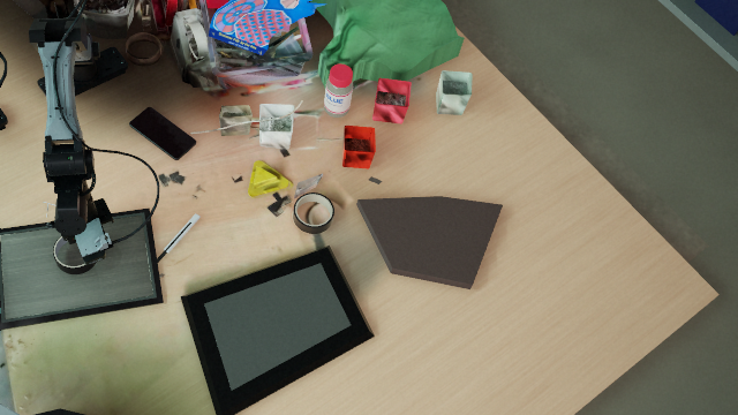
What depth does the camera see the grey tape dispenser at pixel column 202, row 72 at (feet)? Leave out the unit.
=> 6.9
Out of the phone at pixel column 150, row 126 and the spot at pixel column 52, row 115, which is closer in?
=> spot at pixel column 52, row 115
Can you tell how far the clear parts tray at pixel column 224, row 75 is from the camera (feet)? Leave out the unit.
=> 6.7
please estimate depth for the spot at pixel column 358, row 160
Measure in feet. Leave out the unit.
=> 6.7
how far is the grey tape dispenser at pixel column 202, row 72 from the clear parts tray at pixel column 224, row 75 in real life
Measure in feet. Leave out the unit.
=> 0.2
